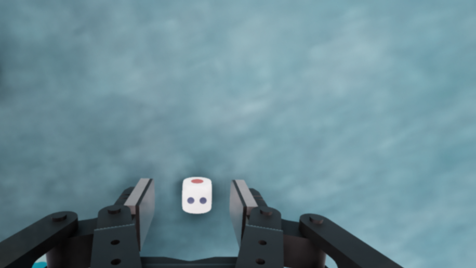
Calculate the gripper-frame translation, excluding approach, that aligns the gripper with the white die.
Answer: 0.3cm to the right, then 0.6cm down.
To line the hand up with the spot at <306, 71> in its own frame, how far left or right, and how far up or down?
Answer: 6.8cm to the right, then 6.9cm up.
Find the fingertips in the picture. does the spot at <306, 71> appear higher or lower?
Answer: Higher.
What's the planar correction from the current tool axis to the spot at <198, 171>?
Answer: 0.3cm to the right, then 0.8cm up.
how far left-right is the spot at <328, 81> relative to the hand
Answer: 8.2cm to the right.
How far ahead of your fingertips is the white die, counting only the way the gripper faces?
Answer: 0.5cm.
